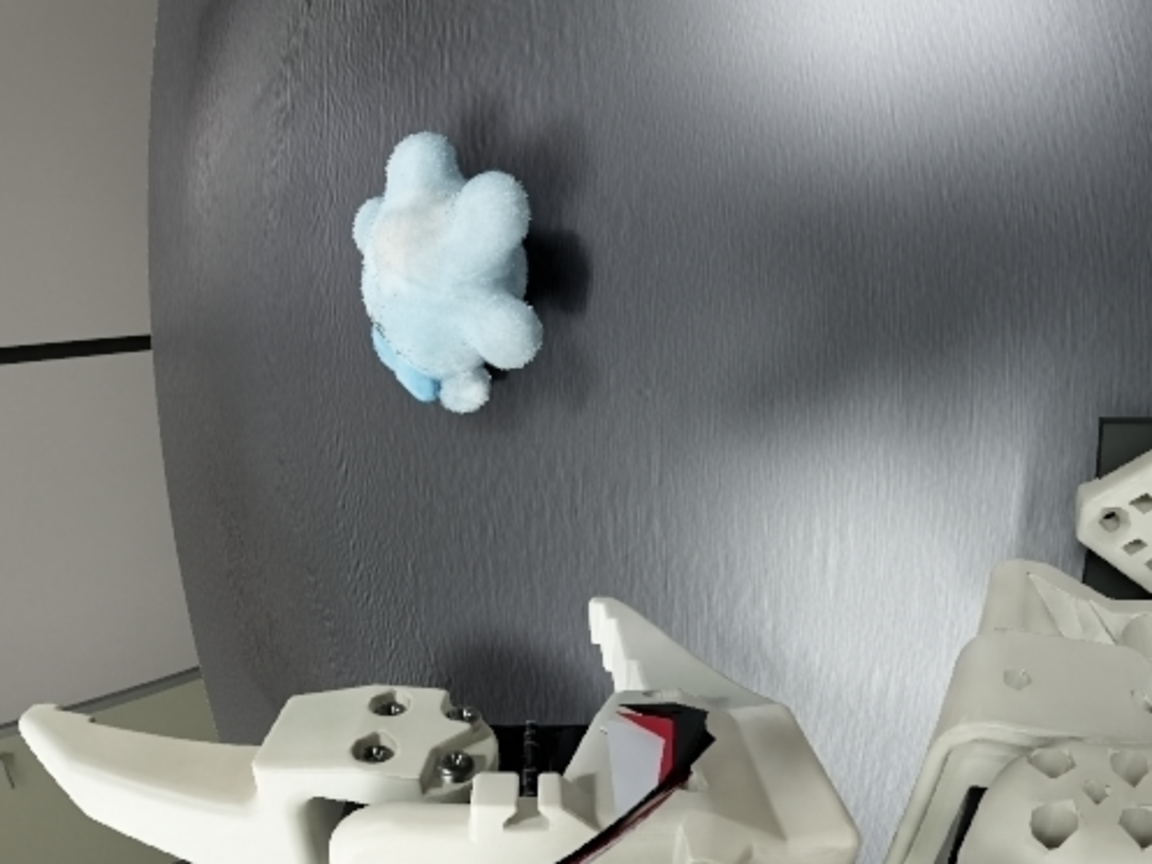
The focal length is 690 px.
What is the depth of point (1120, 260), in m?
0.12
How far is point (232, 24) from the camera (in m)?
0.40
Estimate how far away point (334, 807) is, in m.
0.09
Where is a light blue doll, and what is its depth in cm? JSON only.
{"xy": [453, 295], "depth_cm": 20.9}
